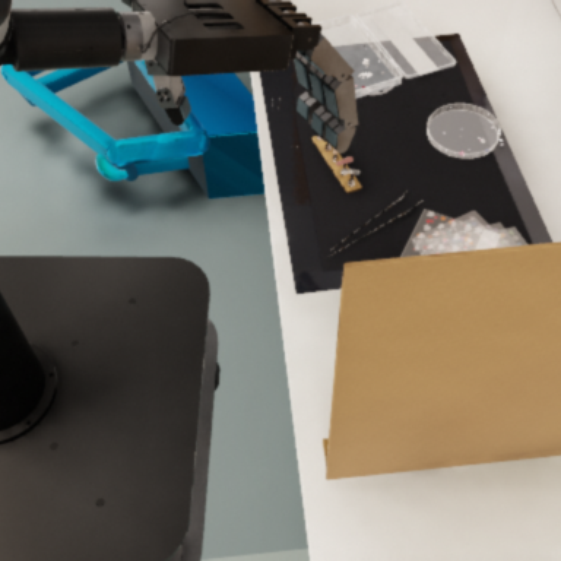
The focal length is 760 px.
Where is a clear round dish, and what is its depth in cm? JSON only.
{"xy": [453, 123], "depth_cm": 108.0}
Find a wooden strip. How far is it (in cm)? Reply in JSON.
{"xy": [332, 161], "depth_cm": 104.2}
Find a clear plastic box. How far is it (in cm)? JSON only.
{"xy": [345, 37], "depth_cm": 120.0}
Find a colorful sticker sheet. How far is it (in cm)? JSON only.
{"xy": [506, 238], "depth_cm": 95.7}
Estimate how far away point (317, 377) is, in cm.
85.5
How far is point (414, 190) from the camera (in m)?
1.011
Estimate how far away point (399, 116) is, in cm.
109.5
